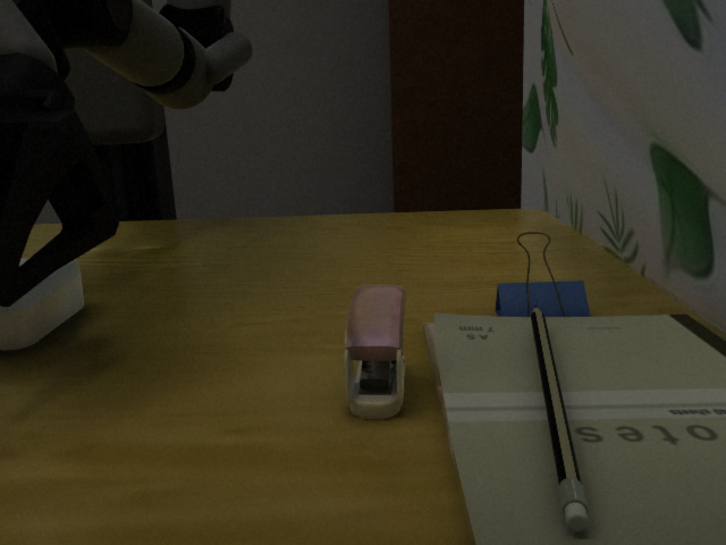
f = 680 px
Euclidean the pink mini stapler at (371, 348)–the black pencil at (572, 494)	108mm
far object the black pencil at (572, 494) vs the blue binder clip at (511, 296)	the blue binder clip
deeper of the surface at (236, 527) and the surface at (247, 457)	the surface at (247, 457)
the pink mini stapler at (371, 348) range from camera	296mm
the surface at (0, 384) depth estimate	352mm
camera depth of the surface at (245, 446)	282mm
